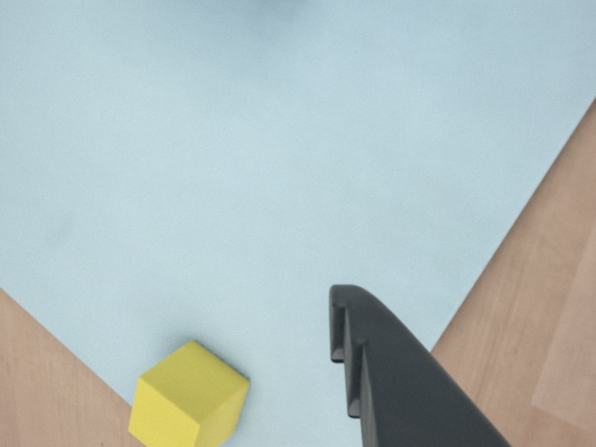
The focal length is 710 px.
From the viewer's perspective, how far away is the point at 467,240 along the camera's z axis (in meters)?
0.160

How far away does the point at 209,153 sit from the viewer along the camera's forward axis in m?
0.194

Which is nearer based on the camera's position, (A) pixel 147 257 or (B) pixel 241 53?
(B) pixel 241 53

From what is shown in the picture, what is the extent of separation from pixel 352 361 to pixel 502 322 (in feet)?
0.279

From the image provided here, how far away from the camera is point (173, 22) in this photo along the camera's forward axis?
0.609 feet

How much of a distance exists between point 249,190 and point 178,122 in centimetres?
2.8

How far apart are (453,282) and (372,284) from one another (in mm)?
22

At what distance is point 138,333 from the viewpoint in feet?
0.790

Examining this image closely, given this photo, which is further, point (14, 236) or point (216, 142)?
point (14, 236)

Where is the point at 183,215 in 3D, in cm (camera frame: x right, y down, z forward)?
(-3.4, -0.2, 20.9)

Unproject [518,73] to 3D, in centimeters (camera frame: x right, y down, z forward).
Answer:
(4.4, -3.0, 14.1)

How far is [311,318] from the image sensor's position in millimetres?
194

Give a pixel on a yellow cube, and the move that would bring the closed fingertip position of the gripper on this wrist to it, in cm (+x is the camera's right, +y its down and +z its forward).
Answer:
[201, 382], offset (-1.8, 3.6, 9.7)

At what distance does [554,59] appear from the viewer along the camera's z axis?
0.136 metres

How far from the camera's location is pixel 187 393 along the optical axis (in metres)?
0.206

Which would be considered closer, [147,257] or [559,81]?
[559,81]

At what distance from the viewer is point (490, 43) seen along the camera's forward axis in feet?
0.466
